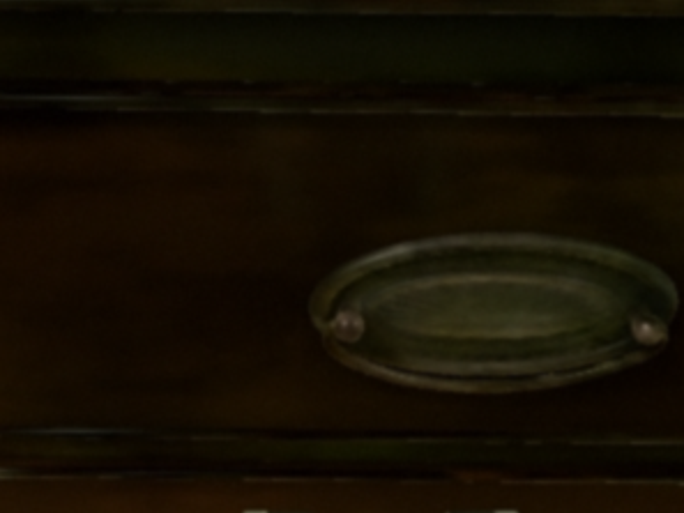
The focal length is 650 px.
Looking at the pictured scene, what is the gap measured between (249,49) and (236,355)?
9.5cm

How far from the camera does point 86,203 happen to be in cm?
16.2

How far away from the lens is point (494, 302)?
183 millimetres

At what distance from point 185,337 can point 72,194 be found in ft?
0.181

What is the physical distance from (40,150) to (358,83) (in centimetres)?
7.9

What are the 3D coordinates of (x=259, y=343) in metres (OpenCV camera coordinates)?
(-0.025, 0.025, 0.195)

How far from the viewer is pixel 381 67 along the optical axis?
146 mm

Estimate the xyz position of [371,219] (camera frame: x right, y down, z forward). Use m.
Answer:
(0.008, -0.010, 0.168)

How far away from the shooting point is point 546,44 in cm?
14.4

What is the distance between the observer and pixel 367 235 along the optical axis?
17.1 centimetres

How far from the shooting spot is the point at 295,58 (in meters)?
0.144

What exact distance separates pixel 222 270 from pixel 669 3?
0.123 m

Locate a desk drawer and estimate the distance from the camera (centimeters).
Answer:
(533, 244), 17.1 centimeters

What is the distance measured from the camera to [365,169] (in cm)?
15.9

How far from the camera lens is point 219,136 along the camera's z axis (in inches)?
5.98
